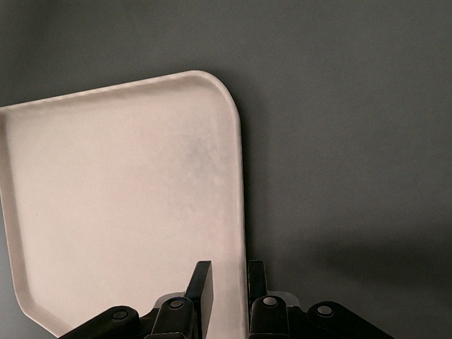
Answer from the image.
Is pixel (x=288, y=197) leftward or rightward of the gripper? Right
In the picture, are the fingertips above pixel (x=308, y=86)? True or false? False
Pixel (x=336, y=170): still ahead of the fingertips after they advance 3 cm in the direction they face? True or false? False
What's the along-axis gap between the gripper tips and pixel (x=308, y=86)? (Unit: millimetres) ~22 mm
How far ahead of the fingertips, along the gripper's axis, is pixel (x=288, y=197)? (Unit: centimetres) ~2.9 cm
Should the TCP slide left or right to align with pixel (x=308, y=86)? Right
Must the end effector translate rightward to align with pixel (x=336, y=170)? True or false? True
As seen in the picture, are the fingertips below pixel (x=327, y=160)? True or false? True
